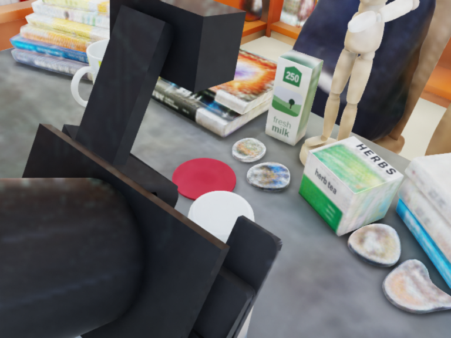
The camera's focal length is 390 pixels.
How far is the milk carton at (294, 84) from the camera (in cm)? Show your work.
True size ~ 13.4 cm
Endpoints: (280, 140), (302, 53)
Size in pixels = sqrt((302 - 280)**2 + (140 - 53)**2) = 90 px
Depth = focal length * true size / size in pixels = 390 * 13.4 / 90 = 58.1 cm
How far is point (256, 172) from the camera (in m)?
0.544
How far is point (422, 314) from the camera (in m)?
0.400
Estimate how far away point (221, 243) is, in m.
0.128
